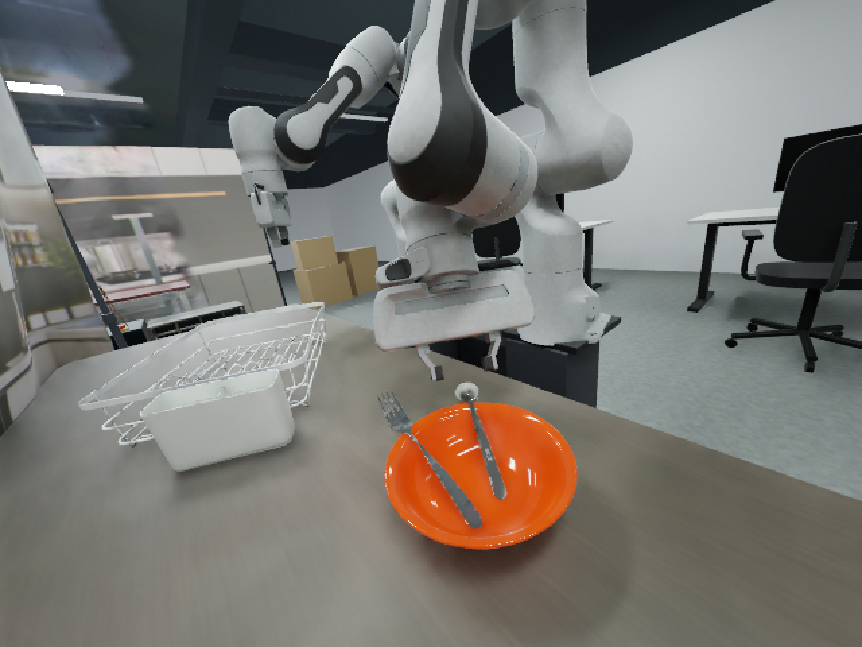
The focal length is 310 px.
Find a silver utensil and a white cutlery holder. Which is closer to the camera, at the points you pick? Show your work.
Silver utensil: at (469, 511), depth ≈ 27.6 cm
White cutlery holder: at (233, 426), depth ≈ 39.8 cm
Compare the depths: 27.6 < 39.8
Closer: silver utensil
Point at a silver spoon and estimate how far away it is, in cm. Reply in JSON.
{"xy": [472, 390], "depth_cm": 39.5}
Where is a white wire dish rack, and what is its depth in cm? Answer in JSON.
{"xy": [103, 405], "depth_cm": 41.1}
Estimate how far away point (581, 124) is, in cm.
47.0
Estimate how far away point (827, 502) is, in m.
0.267
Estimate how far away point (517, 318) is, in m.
0.383
